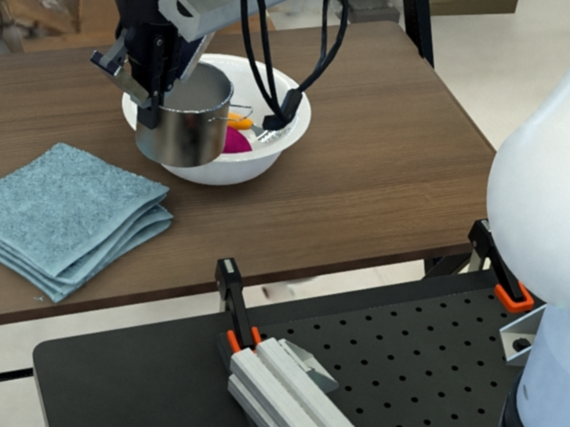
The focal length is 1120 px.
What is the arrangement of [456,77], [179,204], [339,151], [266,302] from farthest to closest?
[456,77], [266,302], [339,151], [179,204]

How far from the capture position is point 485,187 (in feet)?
4.155

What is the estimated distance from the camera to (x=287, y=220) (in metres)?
1.187

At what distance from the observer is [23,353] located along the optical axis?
6.273 ft

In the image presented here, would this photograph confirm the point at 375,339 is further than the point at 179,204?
No

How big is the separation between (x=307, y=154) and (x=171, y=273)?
257 mm

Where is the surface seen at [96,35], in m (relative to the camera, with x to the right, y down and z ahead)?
(-0.425, -0.401, 2.503)

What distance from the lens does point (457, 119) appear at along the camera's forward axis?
4.487ft

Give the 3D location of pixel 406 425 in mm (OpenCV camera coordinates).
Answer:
(101, 175, 927)

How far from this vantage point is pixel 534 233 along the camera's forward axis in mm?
523

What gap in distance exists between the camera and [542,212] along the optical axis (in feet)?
1.697

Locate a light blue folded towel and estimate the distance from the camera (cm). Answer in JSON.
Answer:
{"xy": [20, 214], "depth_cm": 111.6}

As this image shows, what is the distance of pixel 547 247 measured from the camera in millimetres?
520

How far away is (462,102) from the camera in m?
2.661

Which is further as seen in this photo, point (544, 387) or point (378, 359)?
point (378, 359)

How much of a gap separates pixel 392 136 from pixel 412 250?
20.3 cm

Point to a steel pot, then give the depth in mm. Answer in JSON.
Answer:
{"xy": [205, 93], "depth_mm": 1108}

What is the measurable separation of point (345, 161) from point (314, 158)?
0.115 feet

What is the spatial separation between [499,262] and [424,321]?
10.2 centimetres
